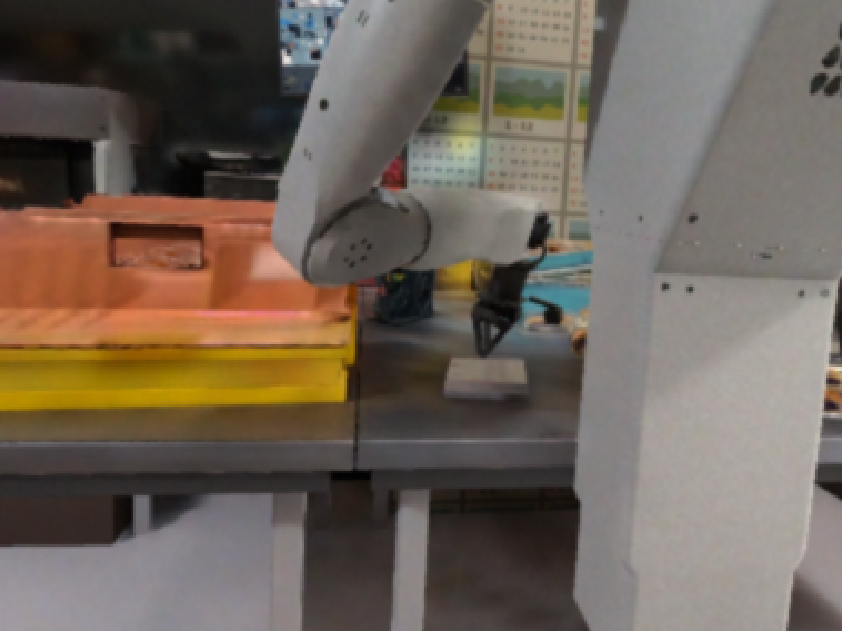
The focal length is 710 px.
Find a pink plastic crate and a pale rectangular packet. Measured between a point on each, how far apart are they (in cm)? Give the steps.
Pink plastic crate: at (1, 276), depth ≈ 86.4 cm
Pale rectangular packet: at (505, 372), depth ≈ 115.8 cm
Gap across the image ≈ 64.0 cm
Depth gap = 115.8 - 86.4 = 29.4 cm
Distance = √(gap across the image² + depth gap²) = √(64.0² + 29.4²) = 70.4 cm
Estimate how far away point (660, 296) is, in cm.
60.5
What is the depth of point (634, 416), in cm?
61.9
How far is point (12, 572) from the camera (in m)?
1.740
